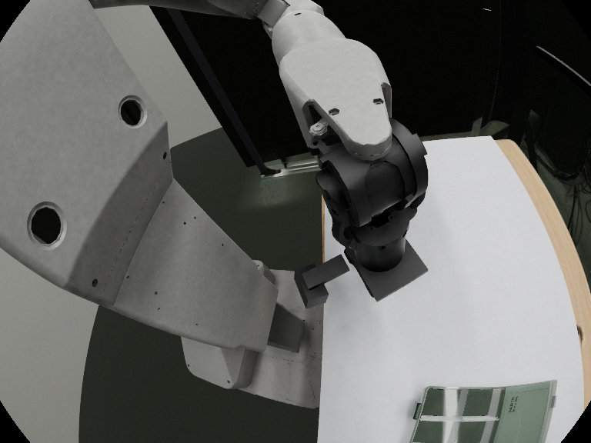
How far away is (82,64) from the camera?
0.10m

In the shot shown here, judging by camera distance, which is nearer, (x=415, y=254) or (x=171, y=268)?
(x=415, y=254)

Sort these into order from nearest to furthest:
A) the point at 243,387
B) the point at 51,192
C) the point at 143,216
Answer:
the point at 51,192
the point at 143,216
the point at 243,387

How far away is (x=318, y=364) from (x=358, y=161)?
0.75 meters

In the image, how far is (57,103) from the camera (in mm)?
92

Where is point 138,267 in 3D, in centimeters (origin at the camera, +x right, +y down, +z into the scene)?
(-17.7, 5.2, 22.5)

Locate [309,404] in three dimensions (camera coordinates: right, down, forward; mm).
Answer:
(46, 590, 610)

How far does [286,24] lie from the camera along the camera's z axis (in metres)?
0.24

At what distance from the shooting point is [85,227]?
0.413 ft

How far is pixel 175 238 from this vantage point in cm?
28.3

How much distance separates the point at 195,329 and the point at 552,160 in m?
1.96

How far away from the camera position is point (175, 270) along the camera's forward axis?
0.911ft

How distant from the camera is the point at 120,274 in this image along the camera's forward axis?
0.20 metres

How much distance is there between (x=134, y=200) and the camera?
0.622ft

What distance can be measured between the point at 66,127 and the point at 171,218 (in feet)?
0.61

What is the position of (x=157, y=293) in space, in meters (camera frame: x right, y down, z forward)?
(-0.168, 0.087, 0.247)

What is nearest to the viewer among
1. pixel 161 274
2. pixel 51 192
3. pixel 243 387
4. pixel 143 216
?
pixel 51 192

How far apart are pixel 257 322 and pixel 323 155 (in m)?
0.42

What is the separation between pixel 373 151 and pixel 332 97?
0.05 m

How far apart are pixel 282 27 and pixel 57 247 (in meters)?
0.35

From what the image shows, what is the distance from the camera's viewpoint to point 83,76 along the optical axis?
106 millimetres

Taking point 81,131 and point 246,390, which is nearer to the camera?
point 81,131
